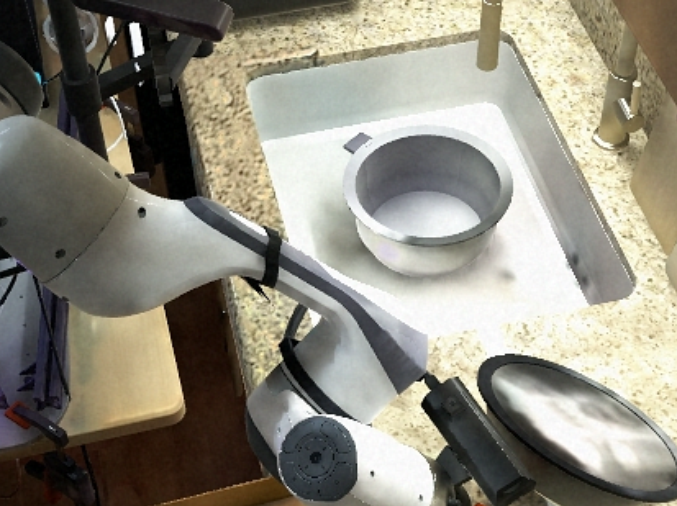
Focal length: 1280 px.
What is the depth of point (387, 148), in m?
1.831
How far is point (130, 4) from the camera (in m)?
1.302
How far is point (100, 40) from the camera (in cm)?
205.0
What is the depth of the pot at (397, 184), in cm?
174.3
